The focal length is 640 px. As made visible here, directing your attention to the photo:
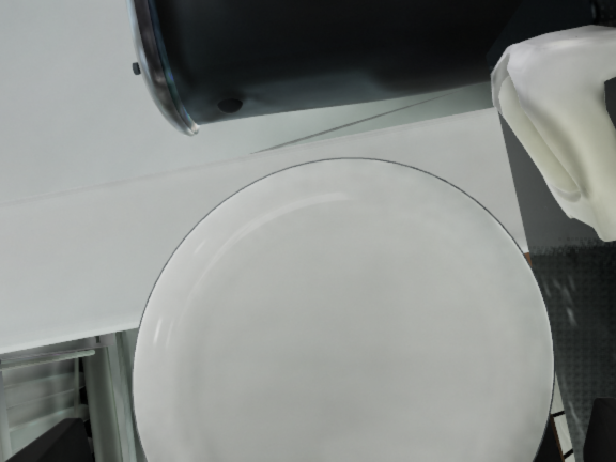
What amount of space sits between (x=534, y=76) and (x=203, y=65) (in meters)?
0.957

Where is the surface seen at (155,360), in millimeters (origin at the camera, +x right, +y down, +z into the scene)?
(-25, 21, 105)

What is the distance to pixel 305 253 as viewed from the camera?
10.6 cm

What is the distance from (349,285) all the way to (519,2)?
4.179ft

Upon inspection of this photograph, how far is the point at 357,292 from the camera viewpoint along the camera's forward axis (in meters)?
0.105

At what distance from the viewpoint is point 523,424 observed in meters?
0.102

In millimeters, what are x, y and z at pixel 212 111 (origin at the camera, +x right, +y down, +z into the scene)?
(-209, -261, 1405)

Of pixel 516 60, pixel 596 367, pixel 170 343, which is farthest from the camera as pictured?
pixel 596 367

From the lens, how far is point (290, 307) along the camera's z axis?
0.105 meters

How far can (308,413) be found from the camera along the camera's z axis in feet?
0.337

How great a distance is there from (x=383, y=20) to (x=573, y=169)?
2.936 feet

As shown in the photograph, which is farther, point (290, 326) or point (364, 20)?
point (364, 20)

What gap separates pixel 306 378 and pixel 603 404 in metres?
0.049

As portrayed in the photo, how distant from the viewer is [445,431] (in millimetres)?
101

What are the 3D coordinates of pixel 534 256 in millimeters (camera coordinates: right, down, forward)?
(239, 27, 677)

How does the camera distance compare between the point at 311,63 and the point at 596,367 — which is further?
the point at 311,63

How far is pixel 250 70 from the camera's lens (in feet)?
4.200

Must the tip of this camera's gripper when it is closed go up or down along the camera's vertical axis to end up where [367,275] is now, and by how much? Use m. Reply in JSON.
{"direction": "up", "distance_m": 0.029}

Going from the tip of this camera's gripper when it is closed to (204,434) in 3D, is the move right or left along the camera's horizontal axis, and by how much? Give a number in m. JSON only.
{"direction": "left", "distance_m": 0.021}

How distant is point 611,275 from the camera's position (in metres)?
0.510

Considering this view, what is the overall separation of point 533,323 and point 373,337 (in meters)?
0.026

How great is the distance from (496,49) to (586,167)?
0.981 feet

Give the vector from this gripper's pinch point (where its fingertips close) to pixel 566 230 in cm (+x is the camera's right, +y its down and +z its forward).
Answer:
(23.0, -3.7, 46.8)

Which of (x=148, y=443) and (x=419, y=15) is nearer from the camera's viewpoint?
(x=148, y=443)

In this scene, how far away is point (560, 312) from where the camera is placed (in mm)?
630

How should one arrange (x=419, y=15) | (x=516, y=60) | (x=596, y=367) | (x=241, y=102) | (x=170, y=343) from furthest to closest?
(x=241, y=102) > (x=419, y=15) > (x=596, y=367) > (x=516, y=60) > (x=170, y=343)

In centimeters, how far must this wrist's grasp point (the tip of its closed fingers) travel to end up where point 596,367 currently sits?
52.8
